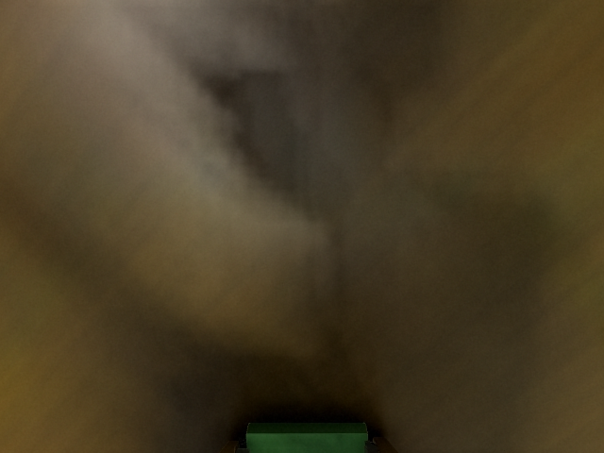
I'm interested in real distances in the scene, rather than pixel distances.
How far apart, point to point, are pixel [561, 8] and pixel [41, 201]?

approximately 9.2 cm

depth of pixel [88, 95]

approximately 6.9 cm

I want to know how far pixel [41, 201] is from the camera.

approximately 7.4 cm

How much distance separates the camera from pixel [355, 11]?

approximately 6.4 cm

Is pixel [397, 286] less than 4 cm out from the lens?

no

